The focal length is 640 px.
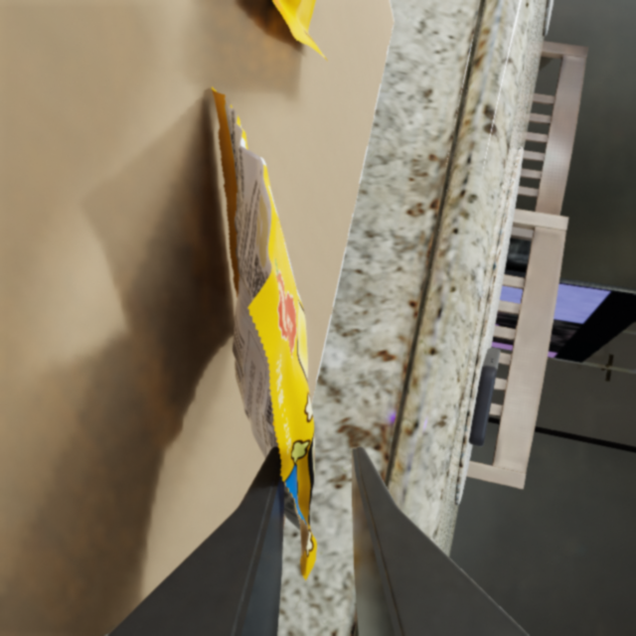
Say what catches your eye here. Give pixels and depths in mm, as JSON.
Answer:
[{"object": "chair", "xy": [520, 386], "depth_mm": 1088}]

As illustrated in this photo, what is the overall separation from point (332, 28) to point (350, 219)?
112 millimetres

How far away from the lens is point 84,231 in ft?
0.49

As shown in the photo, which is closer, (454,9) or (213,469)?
(213,469)

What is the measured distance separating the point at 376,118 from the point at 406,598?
402mm

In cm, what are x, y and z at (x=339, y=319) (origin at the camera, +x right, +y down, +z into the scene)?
(1.4, 0.1, 43.2)

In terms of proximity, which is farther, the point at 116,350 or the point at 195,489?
the point at 195,489

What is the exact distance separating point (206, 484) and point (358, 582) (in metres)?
0.12

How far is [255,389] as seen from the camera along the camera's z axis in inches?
6.47

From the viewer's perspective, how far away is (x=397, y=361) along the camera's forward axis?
0.42 m

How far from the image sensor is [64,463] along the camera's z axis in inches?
6.19

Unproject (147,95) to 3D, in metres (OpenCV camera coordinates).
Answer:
(-0.043, -0.057, 0.164)

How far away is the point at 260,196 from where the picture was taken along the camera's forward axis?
138mm

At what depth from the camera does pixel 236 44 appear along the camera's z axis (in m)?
0.20

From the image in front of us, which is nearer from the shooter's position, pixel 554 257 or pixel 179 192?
pixel 179 192

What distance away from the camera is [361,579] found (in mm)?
131

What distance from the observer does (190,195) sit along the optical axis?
193mm

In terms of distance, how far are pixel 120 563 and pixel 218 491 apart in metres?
0.07
